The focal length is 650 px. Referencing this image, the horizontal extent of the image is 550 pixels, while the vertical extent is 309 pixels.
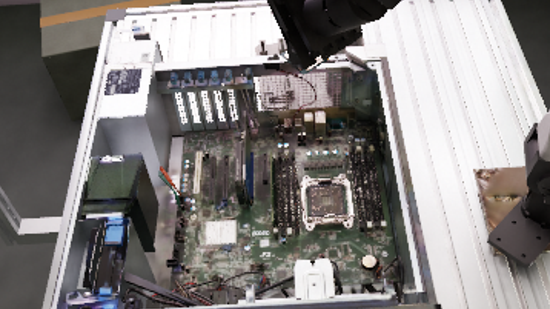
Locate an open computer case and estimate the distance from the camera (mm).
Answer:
(314, 283), 802 mm

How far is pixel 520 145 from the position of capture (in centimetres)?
104.7

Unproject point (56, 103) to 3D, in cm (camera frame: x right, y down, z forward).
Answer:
(-78.1, -18.0, 236.2)

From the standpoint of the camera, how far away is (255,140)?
1.065 meters

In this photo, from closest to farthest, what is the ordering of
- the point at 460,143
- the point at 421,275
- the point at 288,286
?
1. the point at 421,275
2. the point at 288,286
3. the point at 460,143

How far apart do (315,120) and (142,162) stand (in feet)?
1.032

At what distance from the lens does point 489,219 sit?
3.097 ft

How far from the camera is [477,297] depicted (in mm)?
873

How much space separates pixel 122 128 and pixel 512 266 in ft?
1.925

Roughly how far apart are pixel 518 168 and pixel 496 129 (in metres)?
0.105

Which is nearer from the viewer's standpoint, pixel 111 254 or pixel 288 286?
pixel 111 254

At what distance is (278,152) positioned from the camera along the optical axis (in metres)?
1.018

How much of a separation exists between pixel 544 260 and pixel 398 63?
460mm

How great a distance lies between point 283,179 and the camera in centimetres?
100.5

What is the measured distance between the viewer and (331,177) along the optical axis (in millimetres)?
994

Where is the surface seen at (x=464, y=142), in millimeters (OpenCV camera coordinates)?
(313, -20, 1060)

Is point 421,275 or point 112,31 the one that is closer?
point 421,275

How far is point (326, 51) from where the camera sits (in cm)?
80.7
